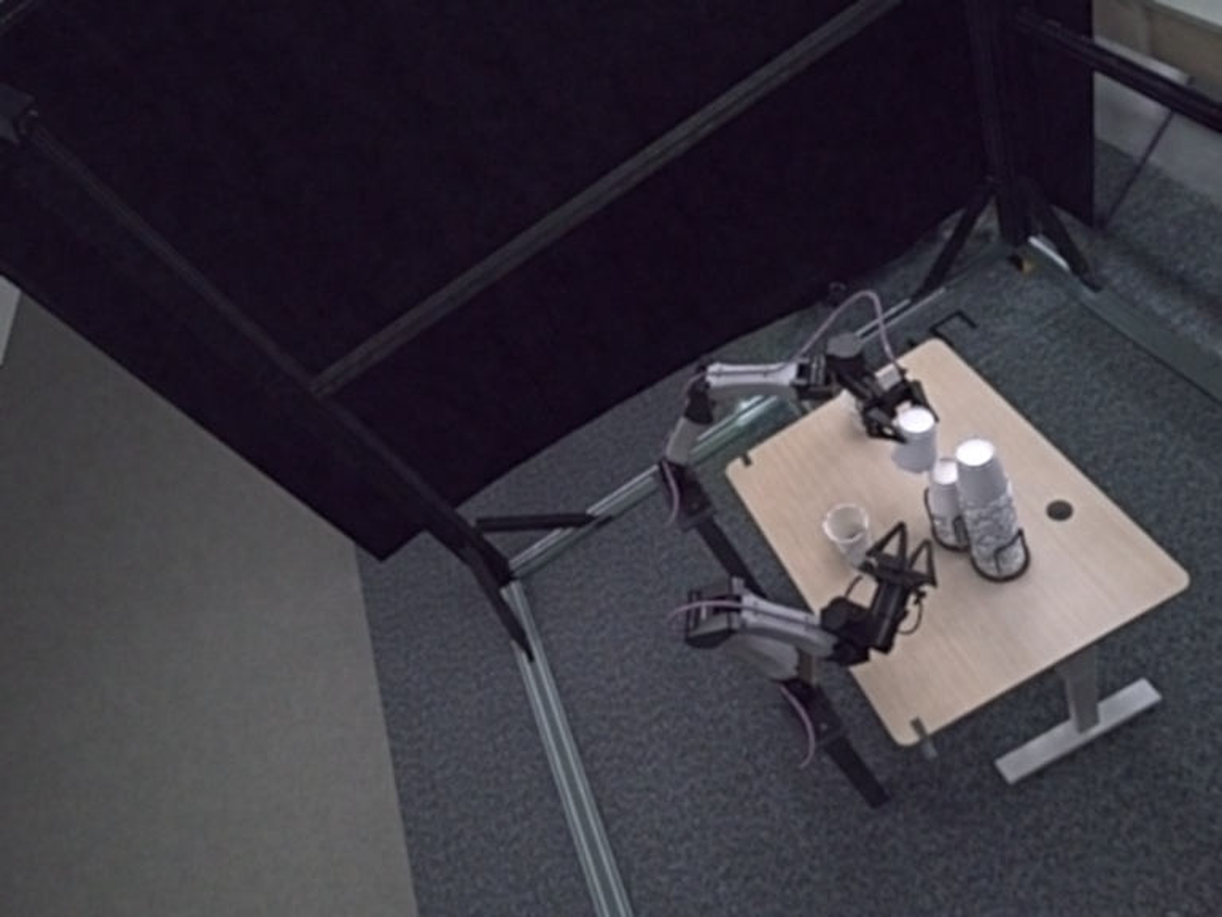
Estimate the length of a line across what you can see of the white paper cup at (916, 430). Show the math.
Actual size ≈ 12.7 cm
Edges: (916, 406), (916, 474)
Size in pixels = 474 - 406 = 68 px
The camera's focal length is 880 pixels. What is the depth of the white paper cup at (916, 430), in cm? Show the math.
Depth = focal length · actual size / size in pixels = 880 · 12.7 / 68 = 164.4 cm
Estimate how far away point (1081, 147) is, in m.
2.714
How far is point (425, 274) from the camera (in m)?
2.841
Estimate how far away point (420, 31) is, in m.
2.298
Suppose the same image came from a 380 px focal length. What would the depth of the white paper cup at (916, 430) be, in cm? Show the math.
Depth = focal length · actual size / size in pixels = 380 · 12.7 / 68 = 71.0 cm
